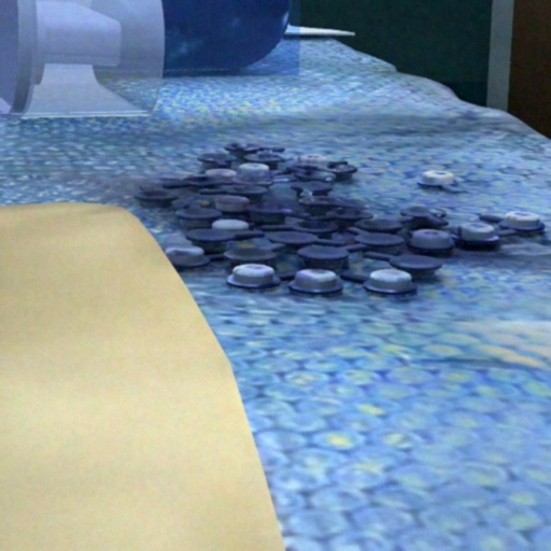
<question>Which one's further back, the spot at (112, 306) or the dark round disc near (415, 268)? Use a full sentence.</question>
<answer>Of the spot at (112, 306) and the dark round disc near (415, 268), the more remote from the camera is the dark round disc near (415, 268).</answer>
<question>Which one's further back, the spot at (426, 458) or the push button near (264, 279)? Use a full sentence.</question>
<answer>Of the spot at (426, 458) and the push button near (264, 279), the more remote from the camera is the push button near (264, 279).</answer>
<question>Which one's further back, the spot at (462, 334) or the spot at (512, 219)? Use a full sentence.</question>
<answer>Of the spot at (462, 334) and the spot at (512, 219), the more remote from the camera is the spot at (512, 219).</answer>
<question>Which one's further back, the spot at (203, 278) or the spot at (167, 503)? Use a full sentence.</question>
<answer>Of the spot at (203, 278) and the spot at (167, 503), the more remote from the camera is the spot at (203, 278).</answer>
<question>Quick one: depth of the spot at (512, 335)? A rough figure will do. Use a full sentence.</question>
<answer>The distance from the camera to the spot at (512, 335) is 0.43 metres.</answer>
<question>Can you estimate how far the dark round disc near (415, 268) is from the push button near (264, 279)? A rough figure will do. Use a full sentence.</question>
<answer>Going straight from the push button near (264, 279) to the dark round disc near (415, 268) covers 0.05 metres.</answer>
